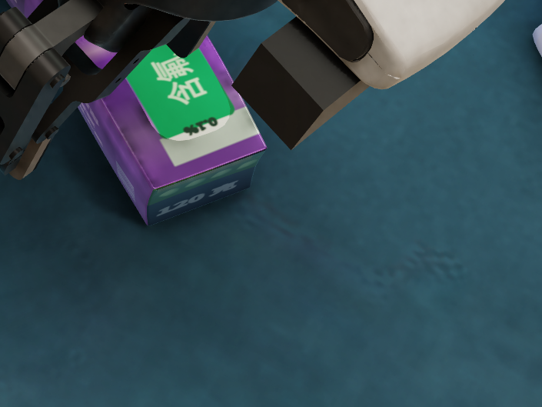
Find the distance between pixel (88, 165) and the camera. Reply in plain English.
The distance between the lens and pixel (88, 165) is 79.4 cm.
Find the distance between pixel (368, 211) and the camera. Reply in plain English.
The distance between the lens and pixel (368, 211) is 80.9 cm.
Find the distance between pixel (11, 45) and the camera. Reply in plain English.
The distance between the lens and pixel (11, 45) is 56.3 cm.
